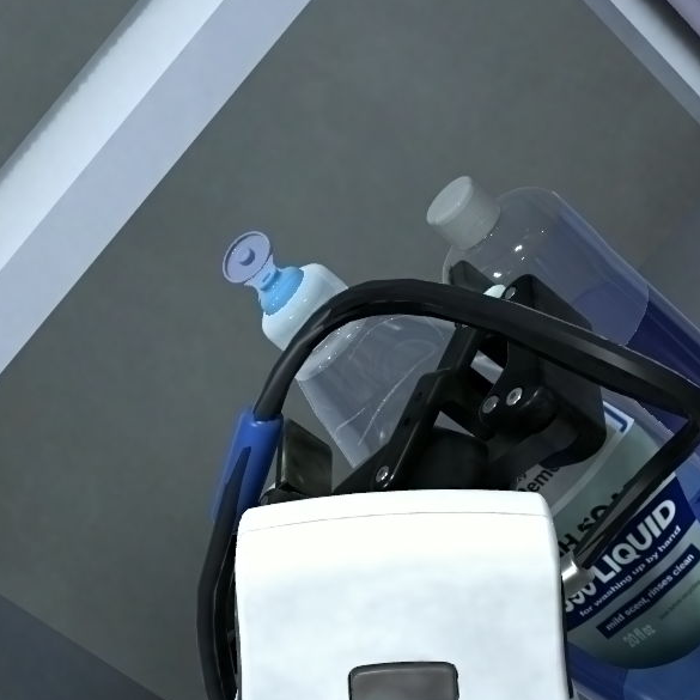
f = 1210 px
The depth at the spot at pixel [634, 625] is 458 mm.
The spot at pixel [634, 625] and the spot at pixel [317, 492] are 133 mm apart.
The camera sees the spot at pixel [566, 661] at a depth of 242 mm.
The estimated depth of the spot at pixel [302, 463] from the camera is 435 mm.
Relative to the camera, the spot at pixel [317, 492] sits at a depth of 429 mm.
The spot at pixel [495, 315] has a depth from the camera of 267 mm.
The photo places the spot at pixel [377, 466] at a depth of 357 mm.
